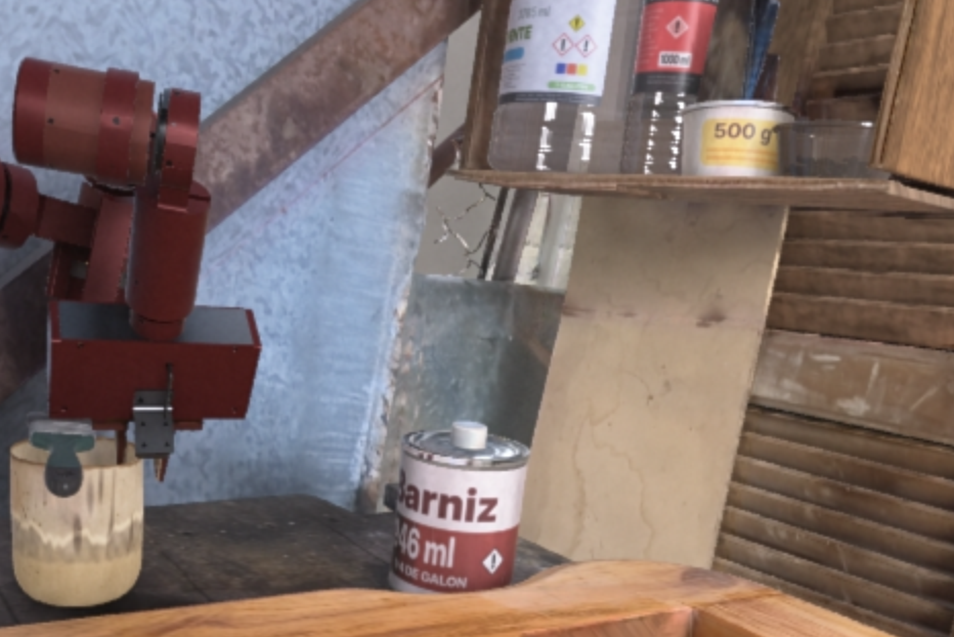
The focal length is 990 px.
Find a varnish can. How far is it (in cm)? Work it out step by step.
Position in the image: (449, 537)
Edges: (395, 508), (519, 520)
Span in the image = √((519 - 395)² + (520 - 508)²) = 125 px
Actual span ≈ 10.4 cm
Depth = focal length · actual span / span in the image = 990 · 10.4 / 125 = 82.4 cm
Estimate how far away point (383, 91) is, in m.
1.122
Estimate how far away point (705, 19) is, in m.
0.931
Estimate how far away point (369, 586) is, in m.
0.856
